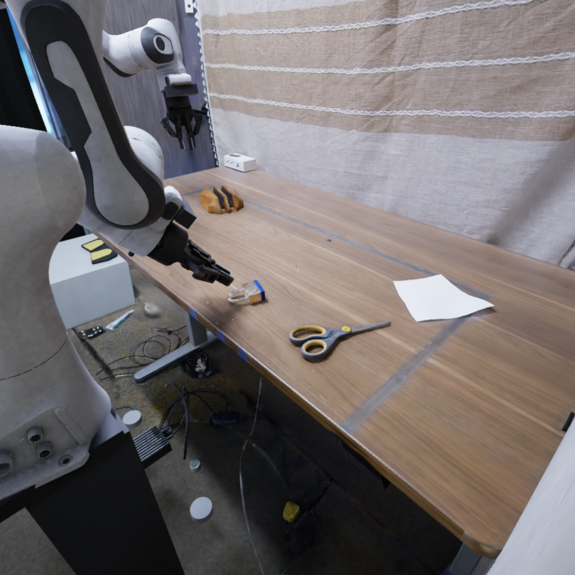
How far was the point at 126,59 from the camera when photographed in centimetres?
104.9

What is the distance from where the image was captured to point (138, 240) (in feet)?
2.04

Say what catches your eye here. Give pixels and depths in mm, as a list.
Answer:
- white sheet [425,305]: 777 mm
- brown wooden block holder [229,202]: 1280 mm
- white box [232,162]: 1624 mm
- grey scissors [322,338]: 692 mm

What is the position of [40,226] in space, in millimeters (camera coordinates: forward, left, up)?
(353, 228, 57)

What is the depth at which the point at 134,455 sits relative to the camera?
1.878 ft

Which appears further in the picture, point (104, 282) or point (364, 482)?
point (104, 282)

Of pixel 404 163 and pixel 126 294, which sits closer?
pixel 404 163

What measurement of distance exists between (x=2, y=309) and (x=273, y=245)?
70.6cm

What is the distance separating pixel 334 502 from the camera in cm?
130.0

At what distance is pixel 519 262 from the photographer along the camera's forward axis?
3.068 feet

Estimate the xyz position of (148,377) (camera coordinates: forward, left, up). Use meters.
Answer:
(1.774, 0.647, -0.422)

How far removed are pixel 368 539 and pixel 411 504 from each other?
0.20 m

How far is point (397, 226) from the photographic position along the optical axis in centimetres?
112.6

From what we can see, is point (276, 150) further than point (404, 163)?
Yes

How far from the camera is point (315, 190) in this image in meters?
1.40

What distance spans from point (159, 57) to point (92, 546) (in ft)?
3.70

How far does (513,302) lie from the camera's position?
2.599 ft

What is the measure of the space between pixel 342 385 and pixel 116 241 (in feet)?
1.43
